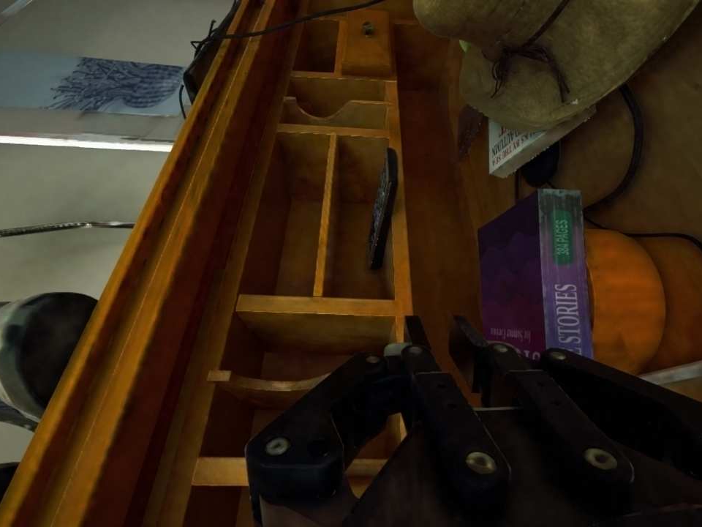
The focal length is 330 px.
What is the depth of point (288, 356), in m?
0.43
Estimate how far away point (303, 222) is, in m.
0.55
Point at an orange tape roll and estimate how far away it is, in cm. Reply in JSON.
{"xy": [620, 291], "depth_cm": 21.2}
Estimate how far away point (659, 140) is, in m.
0.22
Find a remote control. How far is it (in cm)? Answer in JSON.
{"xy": [377, 228], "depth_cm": 40.8}
